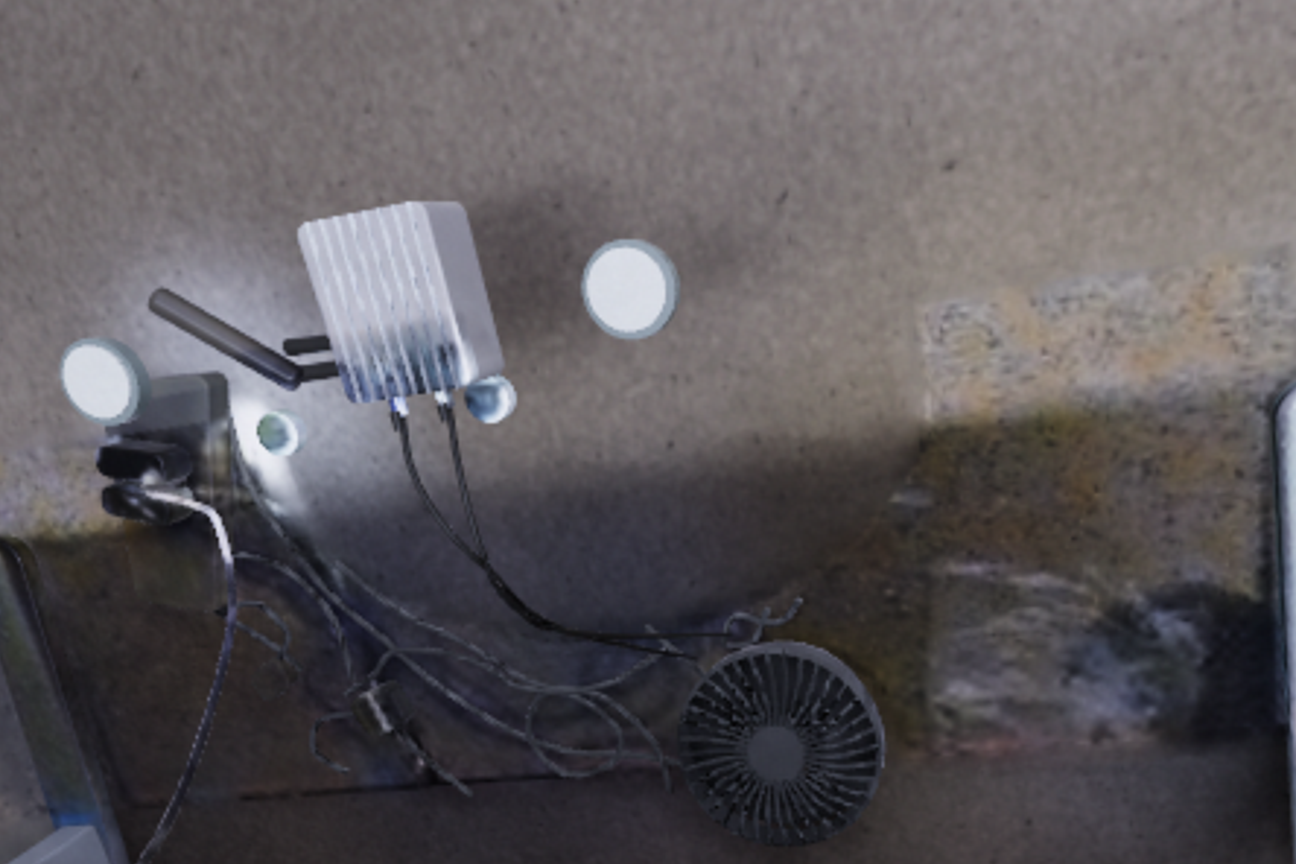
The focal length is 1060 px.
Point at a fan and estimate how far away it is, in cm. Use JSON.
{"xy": [751, 725], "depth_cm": 103.2}
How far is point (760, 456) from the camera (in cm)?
102.7
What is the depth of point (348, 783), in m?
1.237
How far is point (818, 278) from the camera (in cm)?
96.2
